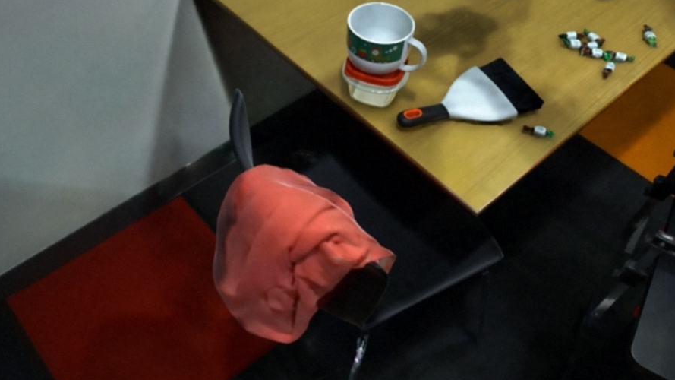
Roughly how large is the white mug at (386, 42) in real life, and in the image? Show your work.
True size ≈ 13.3 cm
Edges: (386, 3), (386, 73)
Size in pixels = 73 − 3 = 70 px
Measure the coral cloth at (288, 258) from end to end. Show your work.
True size ≈ 24.1 cm
Edges: (227, 190), (327, 301)
Size in pixels = √((327 − 227)² + (301 − 190)²) = 149 px
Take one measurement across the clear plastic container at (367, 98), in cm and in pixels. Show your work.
True size ≈ 10.1 cm
Edges: (344, 80), (397, 90)
Size in pixels = √((397 − 344)² + (90 − 80)²) = 54 px
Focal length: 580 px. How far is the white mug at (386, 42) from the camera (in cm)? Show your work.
Distance from the camera = focal length × true size / size in pixels = 580 × 13.3 / 70 = 110.2 cm
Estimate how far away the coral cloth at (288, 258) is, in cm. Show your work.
Distance from the camera = focal length × true size / size in pixels = 580 × 24.1 / 149 = 93.8 cm
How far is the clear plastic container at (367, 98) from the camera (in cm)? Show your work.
Distance from the camera = focal length × true size / size in pixels = 580 × 10.1 / 54 = 108.5 cm
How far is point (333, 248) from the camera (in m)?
0.849
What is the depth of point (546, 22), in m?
1.324
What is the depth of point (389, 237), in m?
1.289
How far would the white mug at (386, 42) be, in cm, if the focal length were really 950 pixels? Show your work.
Distance from the camera = focal length × true size / size in pixels = 950 × 13.3 / 70 = 180.5 cm
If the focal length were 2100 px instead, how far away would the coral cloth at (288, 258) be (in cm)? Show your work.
Distance from the camera = focal length × true size / size in pixels = 2100 × 24.1 / 149 = 339.7 cm
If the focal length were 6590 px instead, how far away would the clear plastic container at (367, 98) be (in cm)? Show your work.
Distance from the camera = focal length × true size / size in pixels = 6590 × 10.1 / 54 = 1232.6 cm
